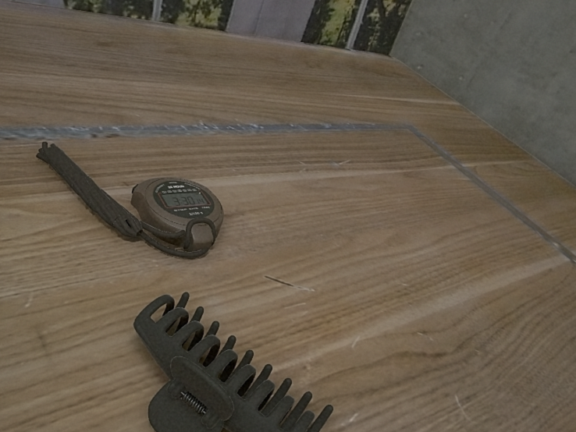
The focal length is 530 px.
How far off is point x=223, y=374 from whoever took this picture?
1. 28.6 cm 2. 16.0 cm

1. 28.6 cm

Tell me how far into the scene point x=1, y=75 sits, measured from the camera.
1. 28.5 cm 2. 45.5 cm 3. 72.6 cm

2. 45.5 cm

What's the 3D distance point x=330, y=14 to point x=223, y=374?
1. 468.4 cm 2. 138.7 cm 3. 75.5 cm 4. 254.9 cm

3. 75.5 cm

need distance point x=1, y=75 to point x=460, y=171
1. 33.5 cm 2. 51.8 cm 3. 80.3 cm

2. 51.8 cm

